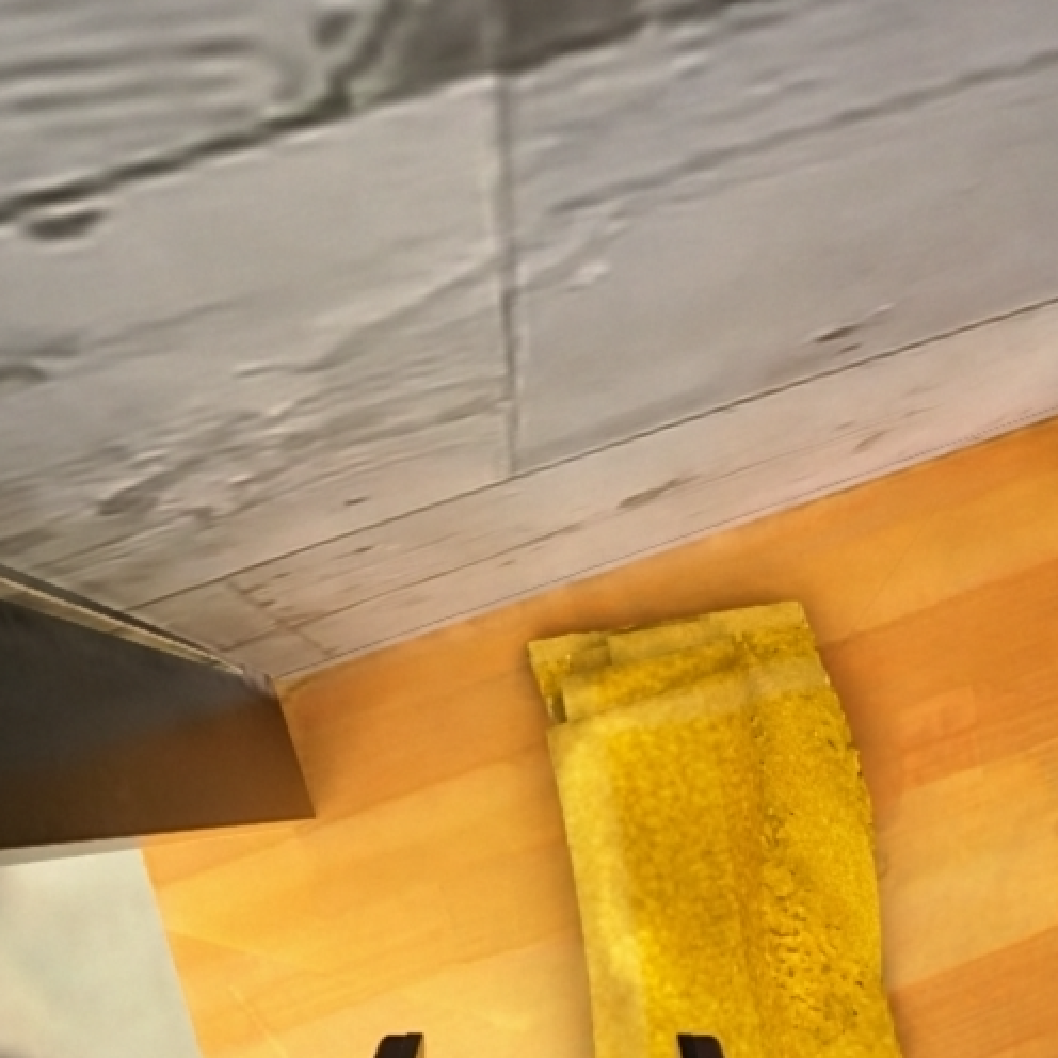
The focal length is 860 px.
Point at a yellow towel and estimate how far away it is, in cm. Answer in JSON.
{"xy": [768, 946], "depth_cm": 28.2}
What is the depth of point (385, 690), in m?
0.301
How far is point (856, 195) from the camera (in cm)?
12.7
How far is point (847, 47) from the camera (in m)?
0.096
